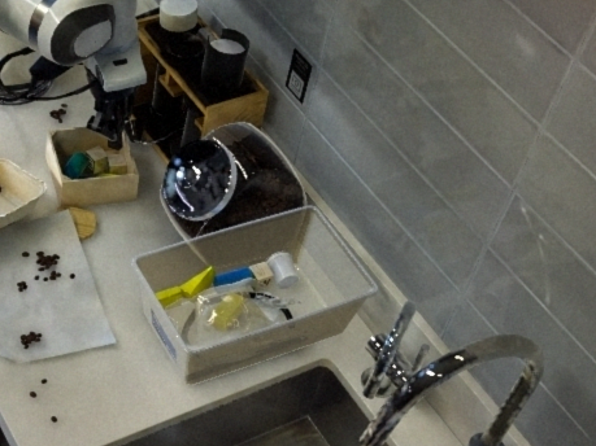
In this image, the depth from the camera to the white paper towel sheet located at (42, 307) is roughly 1.7 m.
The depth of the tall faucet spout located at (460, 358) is 1.3 m.
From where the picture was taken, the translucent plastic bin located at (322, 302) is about 1.8 m away.
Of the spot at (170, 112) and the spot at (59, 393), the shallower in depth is the spot at (59, 393).
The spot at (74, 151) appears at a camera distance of 1.9 m.
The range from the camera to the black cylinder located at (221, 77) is 1.8 m.
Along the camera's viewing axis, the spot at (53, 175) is 1.8 m out.
